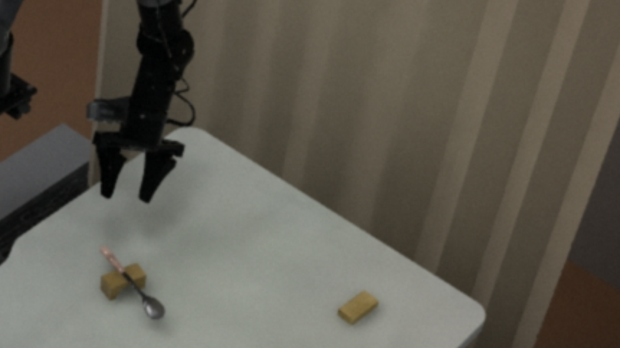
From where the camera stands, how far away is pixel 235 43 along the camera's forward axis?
2.649 m

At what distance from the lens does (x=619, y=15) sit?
2.177 m

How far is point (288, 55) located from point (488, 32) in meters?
0.394

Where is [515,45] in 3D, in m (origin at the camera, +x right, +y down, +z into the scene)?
(0.294, -0.184, 2.282)

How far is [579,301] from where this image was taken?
3.467 metres

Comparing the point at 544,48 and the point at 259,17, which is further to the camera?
the point at 259,17

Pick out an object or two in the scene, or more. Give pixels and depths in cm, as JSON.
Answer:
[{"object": "spoon", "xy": [154, 311], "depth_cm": 218.2}, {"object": "tan wooden block", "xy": [361, 307], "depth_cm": 227.4}]

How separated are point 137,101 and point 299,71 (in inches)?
18.28

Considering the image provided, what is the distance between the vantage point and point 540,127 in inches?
91.84

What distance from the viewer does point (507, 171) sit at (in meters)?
2.441

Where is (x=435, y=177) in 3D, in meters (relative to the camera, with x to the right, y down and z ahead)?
(0.200, 0.006, 2.544)

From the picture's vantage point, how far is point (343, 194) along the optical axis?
2.688 m

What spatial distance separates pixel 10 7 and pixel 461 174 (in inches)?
29.67

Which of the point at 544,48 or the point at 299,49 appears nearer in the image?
the point at 544,48

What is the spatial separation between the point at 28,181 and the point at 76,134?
6.98 inches

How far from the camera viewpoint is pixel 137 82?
2.206m

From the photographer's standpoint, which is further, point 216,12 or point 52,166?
point 52,166

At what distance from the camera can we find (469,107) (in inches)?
94.87
